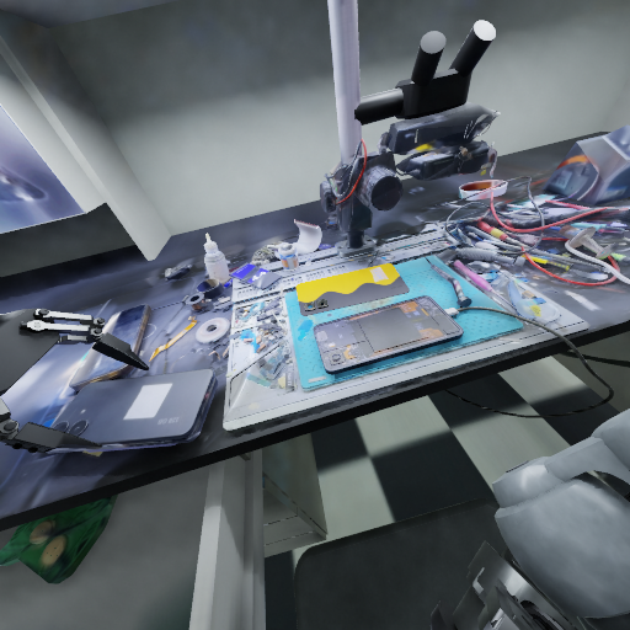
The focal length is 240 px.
Query: Pick the farther one: the grey angular box located at x=603, y=166 or the grey phone located at x=111, y=402. Format: JSON
Result: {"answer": "grey angular box"}
Query: Pick the farther one: the turquoise mat located at x=473, y=319 or the grey base plate located at x=407, y=246. Format: JSON
Result: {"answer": "grey base plate"}
Query: Pick the farther one: point x=101, y=313 or point x=340, y=112. Format: JSON
Result: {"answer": "point x=101, y=313"}
